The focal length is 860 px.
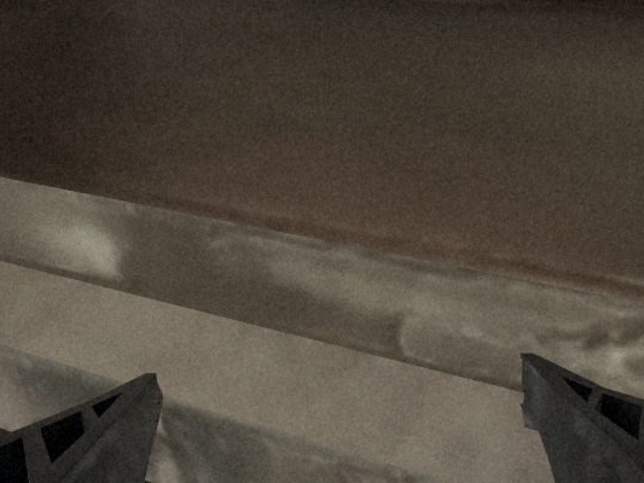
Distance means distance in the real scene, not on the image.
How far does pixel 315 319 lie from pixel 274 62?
5.35 inches

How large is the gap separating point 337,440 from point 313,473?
0.45 inches

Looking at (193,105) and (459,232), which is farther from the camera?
(193,105)

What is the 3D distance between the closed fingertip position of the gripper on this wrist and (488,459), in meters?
0.063

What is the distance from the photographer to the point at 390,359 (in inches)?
7.48

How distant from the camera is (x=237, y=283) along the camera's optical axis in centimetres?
20.3

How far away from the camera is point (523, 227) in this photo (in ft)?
0.602

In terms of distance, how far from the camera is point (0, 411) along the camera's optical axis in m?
0.242

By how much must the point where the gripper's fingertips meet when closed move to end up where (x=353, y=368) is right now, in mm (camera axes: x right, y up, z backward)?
(4, -3, -70)

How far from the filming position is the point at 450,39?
318 mm

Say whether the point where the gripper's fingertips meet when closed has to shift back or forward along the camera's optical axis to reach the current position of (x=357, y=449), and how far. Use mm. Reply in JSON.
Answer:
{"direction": "forward", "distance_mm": 62}

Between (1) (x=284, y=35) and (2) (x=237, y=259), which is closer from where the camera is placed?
(2) (x=237, y=259)

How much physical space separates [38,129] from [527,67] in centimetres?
15.5

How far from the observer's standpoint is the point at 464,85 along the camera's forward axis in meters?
0.270

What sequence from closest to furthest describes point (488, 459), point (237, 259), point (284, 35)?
point (488, 459) → point (237, 259) → point (284, 35)

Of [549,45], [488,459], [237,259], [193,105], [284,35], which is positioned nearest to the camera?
[488,459]

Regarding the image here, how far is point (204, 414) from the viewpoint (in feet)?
0.661

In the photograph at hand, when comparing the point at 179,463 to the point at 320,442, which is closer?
the point at 320,442

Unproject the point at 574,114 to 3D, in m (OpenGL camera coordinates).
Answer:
(0.071, 0.036, -0.242)

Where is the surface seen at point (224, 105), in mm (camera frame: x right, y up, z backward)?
(-30, 42, -266)

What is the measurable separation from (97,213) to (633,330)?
0.424 feet

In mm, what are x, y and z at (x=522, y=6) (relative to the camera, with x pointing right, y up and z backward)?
(83, 97, -355)

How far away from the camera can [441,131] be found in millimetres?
236

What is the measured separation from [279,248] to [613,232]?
0.072 metres

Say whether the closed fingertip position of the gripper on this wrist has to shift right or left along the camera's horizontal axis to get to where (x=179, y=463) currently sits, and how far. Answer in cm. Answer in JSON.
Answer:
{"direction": "left", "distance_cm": 3.8}

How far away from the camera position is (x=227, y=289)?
20.5 cm

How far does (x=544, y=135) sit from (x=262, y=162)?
0.075 m
